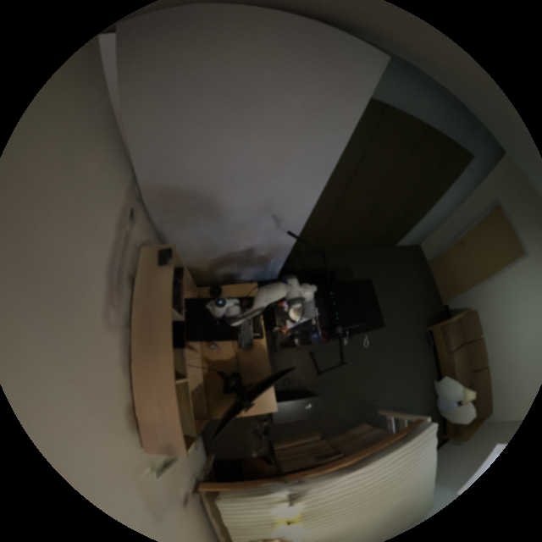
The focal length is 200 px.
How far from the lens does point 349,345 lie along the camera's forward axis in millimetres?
2522

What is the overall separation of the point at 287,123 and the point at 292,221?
931mm

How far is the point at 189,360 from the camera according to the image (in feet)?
4.967

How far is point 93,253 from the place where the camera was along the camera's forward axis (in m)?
0.660

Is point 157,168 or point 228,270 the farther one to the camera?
point 228,270

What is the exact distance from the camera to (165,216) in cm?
137.2

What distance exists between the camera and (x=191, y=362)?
4.958ft

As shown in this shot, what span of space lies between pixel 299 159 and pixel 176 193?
855mm

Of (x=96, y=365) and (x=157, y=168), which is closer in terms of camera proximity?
(x=96, y=365)

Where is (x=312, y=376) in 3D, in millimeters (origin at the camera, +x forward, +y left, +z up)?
(2291, -521, -1337)

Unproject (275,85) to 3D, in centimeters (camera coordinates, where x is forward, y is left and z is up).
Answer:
(70.5, -2.3, 91.6)

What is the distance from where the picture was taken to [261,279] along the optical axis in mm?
2765

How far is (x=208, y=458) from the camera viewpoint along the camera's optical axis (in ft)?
4.997

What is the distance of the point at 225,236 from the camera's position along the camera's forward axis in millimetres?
1776

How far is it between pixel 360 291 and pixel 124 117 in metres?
2.472

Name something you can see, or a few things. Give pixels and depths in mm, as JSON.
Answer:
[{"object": "black rectangular panel", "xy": [352, 305], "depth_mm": 1834}, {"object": "black computer monitor", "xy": [229, 417], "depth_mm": 958}]

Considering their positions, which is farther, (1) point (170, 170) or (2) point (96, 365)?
(1) point (170, 170)

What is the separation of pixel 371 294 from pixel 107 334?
2.340 metres
